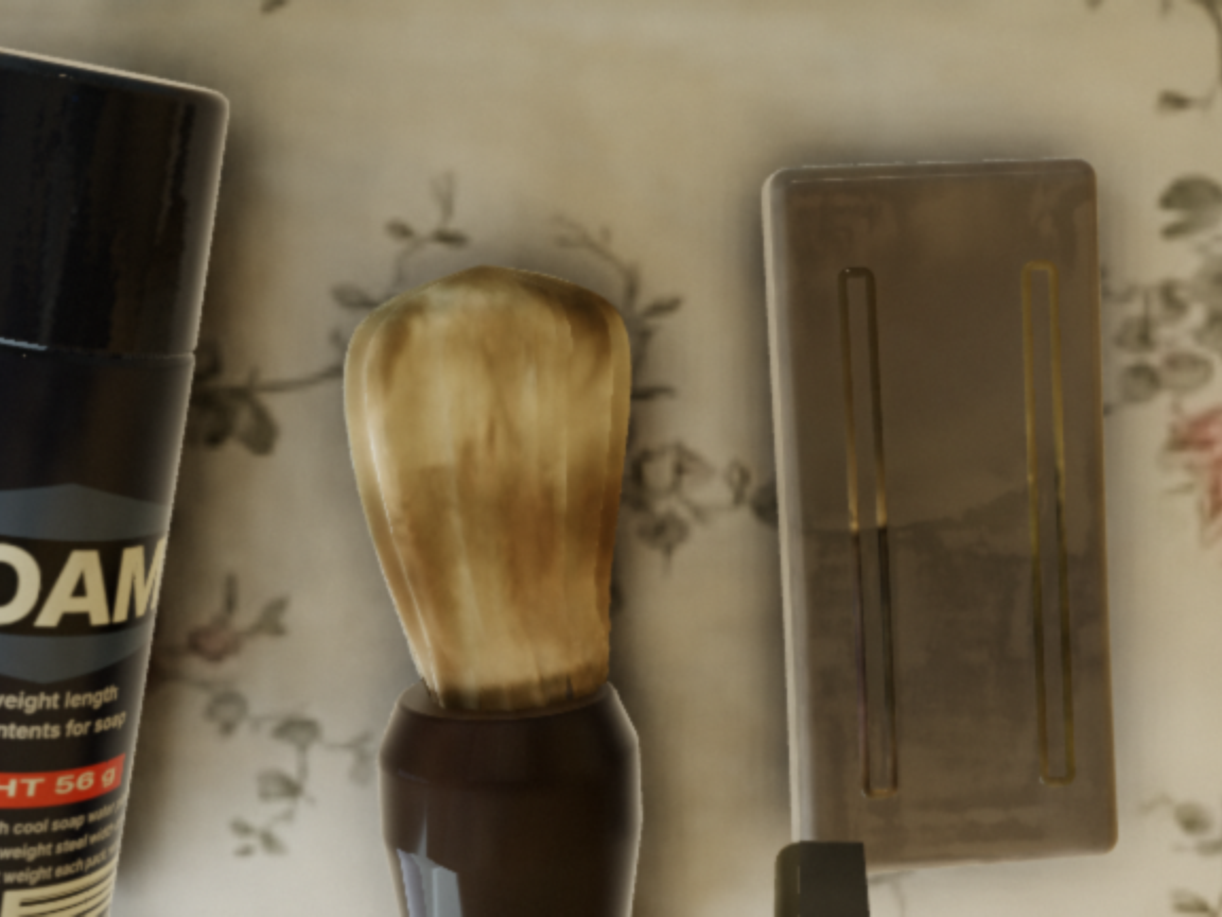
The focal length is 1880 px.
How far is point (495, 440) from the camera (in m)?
0.235
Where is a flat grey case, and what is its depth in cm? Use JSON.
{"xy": [904, 610], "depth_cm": 25.0}
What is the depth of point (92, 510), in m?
0.227
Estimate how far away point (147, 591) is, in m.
0.239
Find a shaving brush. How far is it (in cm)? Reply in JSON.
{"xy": [516, 682], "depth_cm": 24.2}
